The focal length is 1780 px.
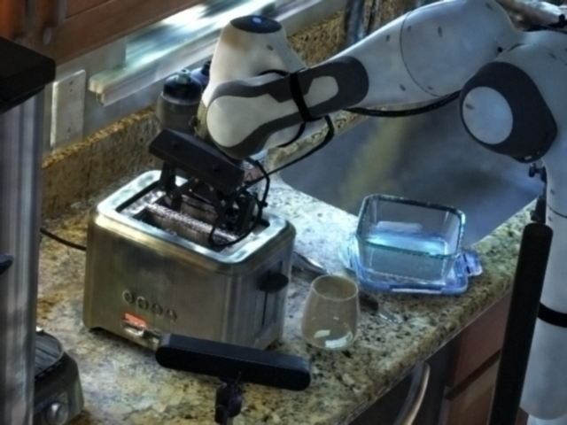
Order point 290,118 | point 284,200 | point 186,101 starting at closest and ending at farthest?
point 290,118 < point 186,101 < point 284,200

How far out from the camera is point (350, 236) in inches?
112.68

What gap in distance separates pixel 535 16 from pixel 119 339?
1453mm

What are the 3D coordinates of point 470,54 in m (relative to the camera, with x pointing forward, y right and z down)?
(2.054, 0.216, -0.183)

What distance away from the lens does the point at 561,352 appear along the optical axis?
2044 mm

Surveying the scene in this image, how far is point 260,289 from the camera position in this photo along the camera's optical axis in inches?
96.10

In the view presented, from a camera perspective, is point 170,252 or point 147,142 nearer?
point 170,252

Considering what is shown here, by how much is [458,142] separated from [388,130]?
0.864 ft

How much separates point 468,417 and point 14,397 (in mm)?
1591

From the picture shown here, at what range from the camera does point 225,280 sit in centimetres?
237.8

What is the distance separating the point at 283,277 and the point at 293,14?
0.918 metres

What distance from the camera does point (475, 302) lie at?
2.732 meters

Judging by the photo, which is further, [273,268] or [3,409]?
[273,268]

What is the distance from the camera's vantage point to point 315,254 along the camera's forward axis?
110.39 inches

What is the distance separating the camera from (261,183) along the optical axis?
9.439ft

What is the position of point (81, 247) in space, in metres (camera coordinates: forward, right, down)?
(2.626, -0.299, 0.052)

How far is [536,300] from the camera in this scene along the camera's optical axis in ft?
5.886

